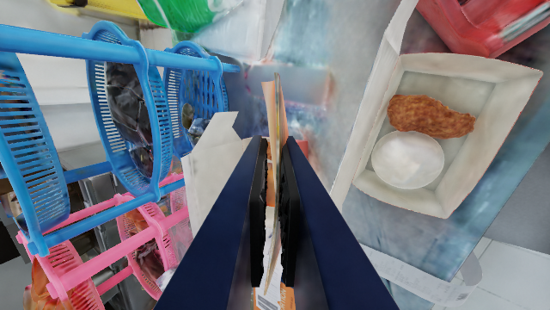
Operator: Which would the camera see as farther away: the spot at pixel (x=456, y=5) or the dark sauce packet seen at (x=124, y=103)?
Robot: Between the dark sauce packet seen at (x=124, y=103) and the spot at pixel (x=456, y=5), the one that lies farther from the camera is the dark sauce packet seen at (x=124, y=103).
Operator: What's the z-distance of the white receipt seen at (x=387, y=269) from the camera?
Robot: The z-distance from the camera to the white receipt seen at (x=387, y=269) is 37.2cm.
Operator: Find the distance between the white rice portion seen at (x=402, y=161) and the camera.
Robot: The range from the camera to the white rice portion seen at (x=402, y=161) is 26.2cm.
